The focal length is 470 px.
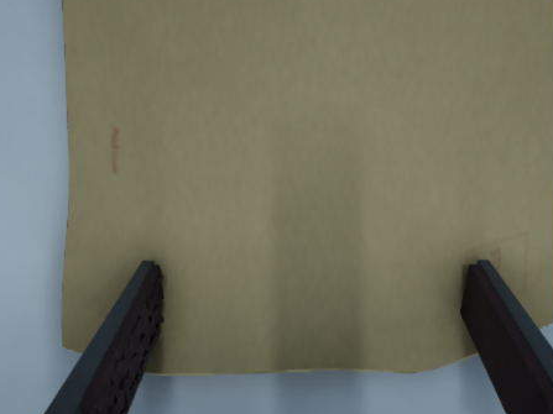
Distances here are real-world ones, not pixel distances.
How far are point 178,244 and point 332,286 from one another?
0.165 feet

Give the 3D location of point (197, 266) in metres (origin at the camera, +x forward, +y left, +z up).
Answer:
(0.150, 0.025, -0.019)

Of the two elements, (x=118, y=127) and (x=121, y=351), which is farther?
(x=118, y=127)

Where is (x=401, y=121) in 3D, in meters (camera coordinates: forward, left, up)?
(0.152, -0.041, 0.028)

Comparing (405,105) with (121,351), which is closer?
(121,351)

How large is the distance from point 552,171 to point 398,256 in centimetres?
5.7

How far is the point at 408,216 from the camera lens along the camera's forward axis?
15.0 cm

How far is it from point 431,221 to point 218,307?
0.239 feet

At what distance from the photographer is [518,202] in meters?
0.149

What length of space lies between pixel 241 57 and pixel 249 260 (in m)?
0.065

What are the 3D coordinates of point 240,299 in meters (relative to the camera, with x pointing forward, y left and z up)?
(0.148, 0.011, -0.029)

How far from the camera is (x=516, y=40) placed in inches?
5.90

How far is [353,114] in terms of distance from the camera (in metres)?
0.153

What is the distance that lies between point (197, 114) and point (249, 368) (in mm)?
82

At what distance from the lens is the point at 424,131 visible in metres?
0.151

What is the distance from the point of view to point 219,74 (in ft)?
0.509

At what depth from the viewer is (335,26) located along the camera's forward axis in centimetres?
15.3

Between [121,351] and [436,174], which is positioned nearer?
[121,351]

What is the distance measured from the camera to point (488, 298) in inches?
4.97

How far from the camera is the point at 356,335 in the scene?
0.487 feet

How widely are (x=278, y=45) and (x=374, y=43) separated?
0.031m
